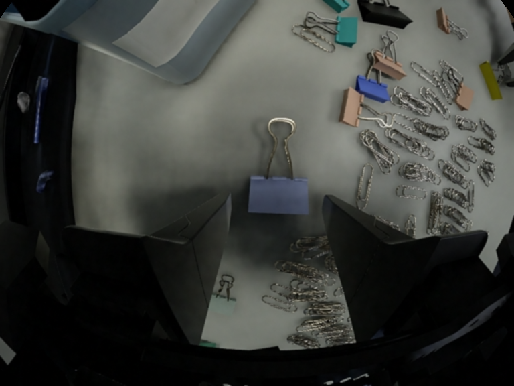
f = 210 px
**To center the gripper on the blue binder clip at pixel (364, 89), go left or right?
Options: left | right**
right

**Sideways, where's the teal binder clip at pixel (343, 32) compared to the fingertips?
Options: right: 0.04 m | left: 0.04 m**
right: 0.04 m

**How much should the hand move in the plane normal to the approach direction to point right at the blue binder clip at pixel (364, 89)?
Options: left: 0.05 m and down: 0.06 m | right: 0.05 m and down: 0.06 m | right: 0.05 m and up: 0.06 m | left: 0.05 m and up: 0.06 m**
right: 0.05 m and up: 0.06 m

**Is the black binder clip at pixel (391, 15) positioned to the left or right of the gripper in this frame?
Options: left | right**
right

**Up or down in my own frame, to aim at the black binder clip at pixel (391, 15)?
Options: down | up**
up

